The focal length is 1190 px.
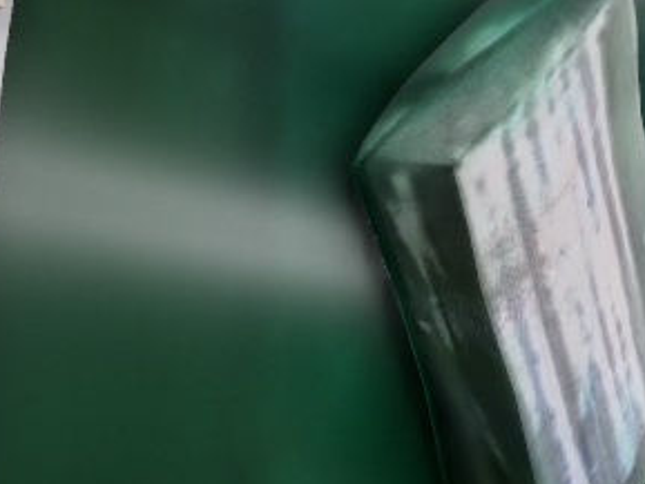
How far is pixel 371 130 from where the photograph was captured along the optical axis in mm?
369

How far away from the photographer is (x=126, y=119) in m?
0.293

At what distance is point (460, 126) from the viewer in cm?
35.2

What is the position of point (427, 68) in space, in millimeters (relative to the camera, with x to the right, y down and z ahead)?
(34, -56, 382)

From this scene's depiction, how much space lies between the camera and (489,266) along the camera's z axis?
1.189 ft

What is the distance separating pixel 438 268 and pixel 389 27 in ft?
0.266

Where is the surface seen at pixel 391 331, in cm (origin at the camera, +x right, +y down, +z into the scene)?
(2.3, 3.0, 40.4)

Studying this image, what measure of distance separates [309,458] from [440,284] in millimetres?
68

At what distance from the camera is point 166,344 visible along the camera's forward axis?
313mm

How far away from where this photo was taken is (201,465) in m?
0.330

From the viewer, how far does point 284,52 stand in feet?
1.122

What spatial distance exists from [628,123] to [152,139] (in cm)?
22.1

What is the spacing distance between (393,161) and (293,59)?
0.138 ft

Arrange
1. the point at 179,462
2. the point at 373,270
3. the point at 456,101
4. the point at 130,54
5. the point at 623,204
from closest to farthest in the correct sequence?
1. the point at 130,54
2. the point at 179,462
3. the point at 456,101
4. the point at 373,270
5. the point at 623,204

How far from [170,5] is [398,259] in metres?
0.116

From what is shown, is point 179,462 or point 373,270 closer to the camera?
point 179,462

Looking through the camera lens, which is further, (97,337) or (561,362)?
(561,362)

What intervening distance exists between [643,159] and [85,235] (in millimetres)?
274

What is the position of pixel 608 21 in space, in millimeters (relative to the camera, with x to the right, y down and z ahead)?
(96, -74, 402)

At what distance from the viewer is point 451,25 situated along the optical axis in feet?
1.372

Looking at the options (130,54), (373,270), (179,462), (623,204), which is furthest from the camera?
(623,204)

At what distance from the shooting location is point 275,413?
35.5 cm
